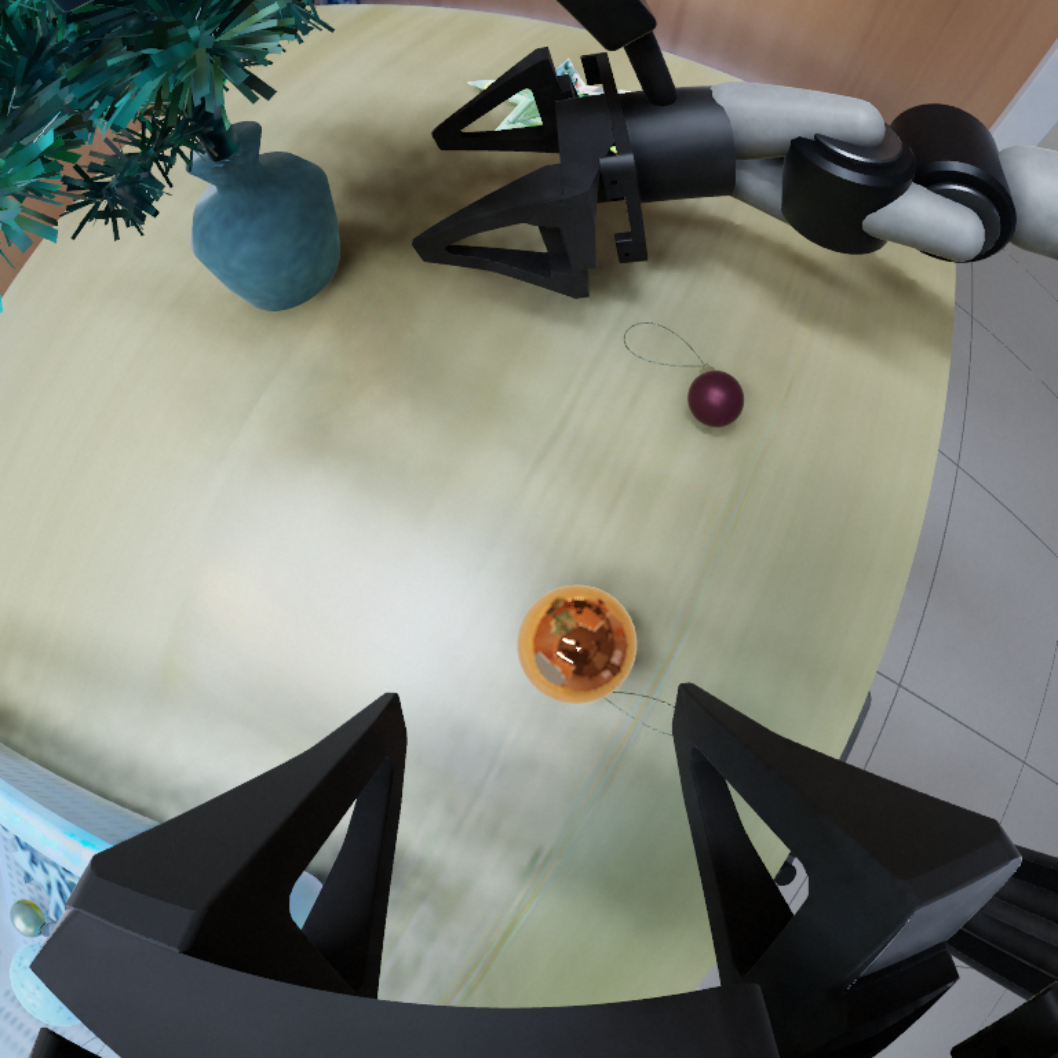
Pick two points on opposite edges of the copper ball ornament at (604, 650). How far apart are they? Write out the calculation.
Actual size ≈ 3.9 cm
Opposite edges: (588, 702), (619, 603)
Apparent size = √((619 − 588)² + (702 − 603)²) = 104 px
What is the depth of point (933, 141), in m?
0.13
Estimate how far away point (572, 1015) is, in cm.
2.8
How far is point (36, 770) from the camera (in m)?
0.18
